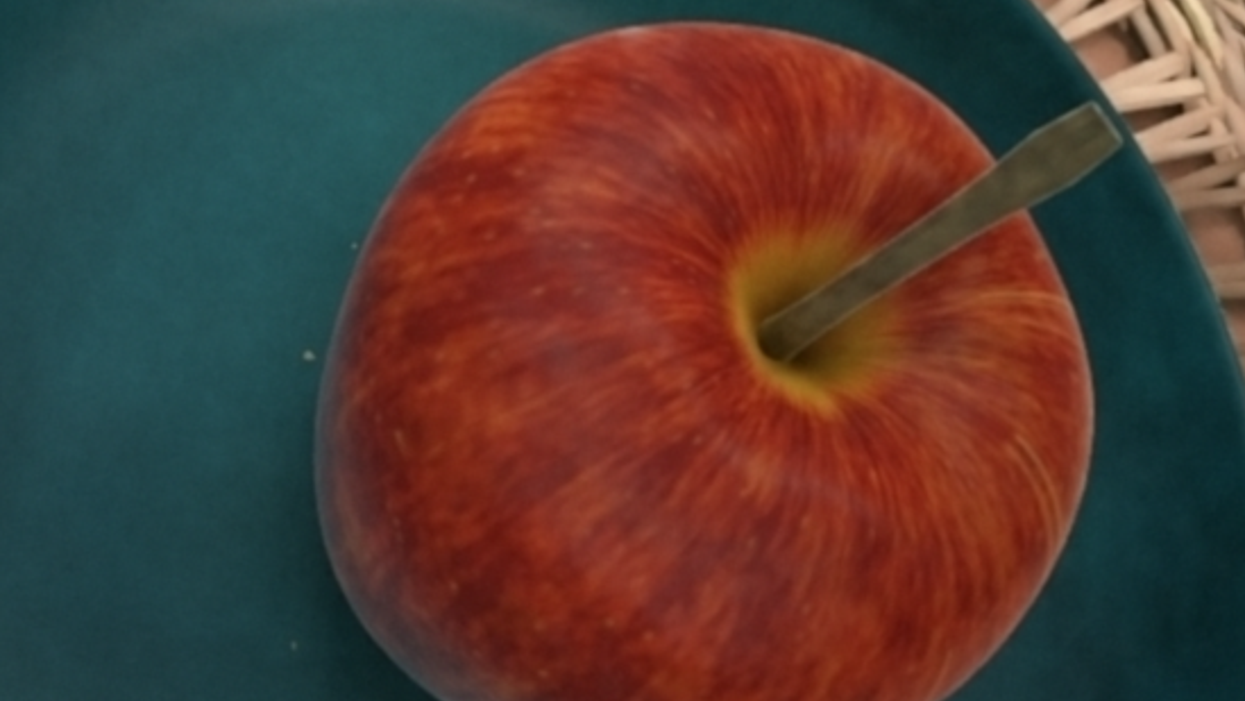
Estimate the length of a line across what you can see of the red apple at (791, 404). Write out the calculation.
True span: about 7.2 cm
Edge pixels: (327, 357), (1091, 435)
Span in the image = sqrt((1091 - 327)^2 + (435 - 357)^2) = 768 px
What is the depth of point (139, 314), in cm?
23.6
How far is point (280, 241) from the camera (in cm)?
24.7
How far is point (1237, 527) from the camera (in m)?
0.247
